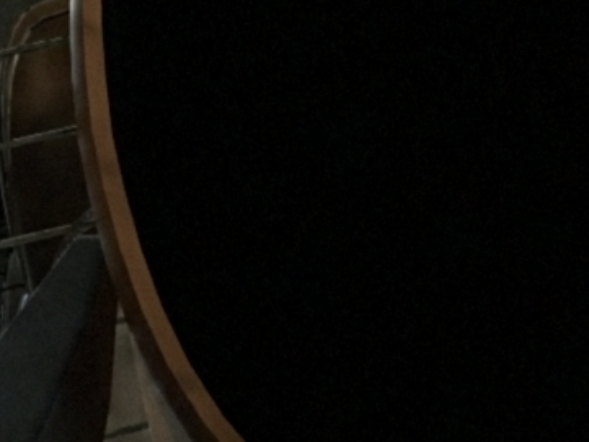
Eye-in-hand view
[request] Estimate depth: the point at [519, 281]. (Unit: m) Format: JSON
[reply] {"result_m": 0.238}
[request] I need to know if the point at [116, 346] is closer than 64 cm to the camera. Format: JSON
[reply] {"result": true}
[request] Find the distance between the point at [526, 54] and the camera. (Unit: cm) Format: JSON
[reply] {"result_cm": 14.4}
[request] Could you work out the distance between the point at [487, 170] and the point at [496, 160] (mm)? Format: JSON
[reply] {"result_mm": 6}
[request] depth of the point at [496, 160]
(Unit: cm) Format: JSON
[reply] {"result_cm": 26.3}
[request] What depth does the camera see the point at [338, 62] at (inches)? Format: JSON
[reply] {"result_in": 11.2}
